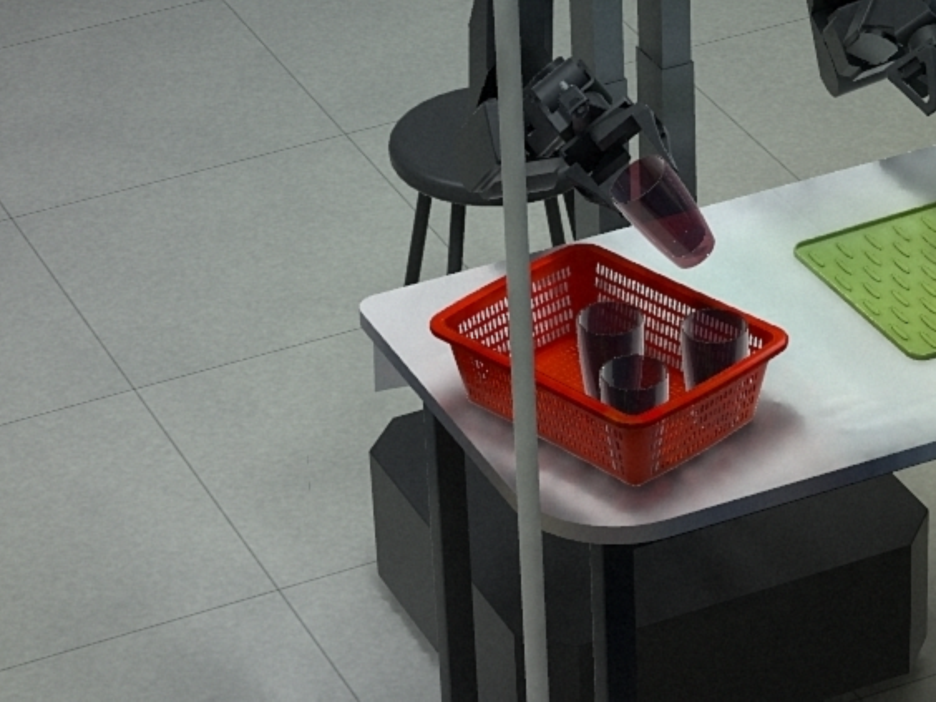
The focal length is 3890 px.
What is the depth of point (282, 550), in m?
5.579
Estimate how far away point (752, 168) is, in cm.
646.9
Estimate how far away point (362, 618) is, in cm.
542.6
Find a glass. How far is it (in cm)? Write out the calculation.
Pixel: (648, 209)
Edge pixels: (627, 167), (704, 260)
Size in the image = sqrt((704 - 627)**2 + (260 - 167)**2) = 121 px
Real size ~ 13.8 cm
Depth = focal length * real size / size in the image = 3890 * 13.8 / 121 = 443.7 cm
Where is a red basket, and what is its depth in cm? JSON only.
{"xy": [588, 433], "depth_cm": 434.8}
